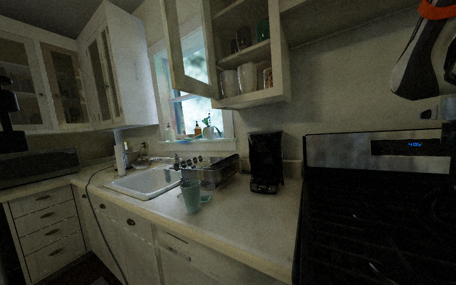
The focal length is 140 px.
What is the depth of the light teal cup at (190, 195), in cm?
59.3
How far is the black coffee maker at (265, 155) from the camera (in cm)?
72.4
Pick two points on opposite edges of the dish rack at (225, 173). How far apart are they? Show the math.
Physical span ≈ 41.0 cm
Edge pixels: (175, 170), (233, 173)
Span in pixels = sqrt((233 - 175)^2 + (173 - 170)^2) = 58 px
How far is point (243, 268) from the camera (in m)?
0.416
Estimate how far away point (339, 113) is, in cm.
74.4
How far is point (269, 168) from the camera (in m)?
0.882
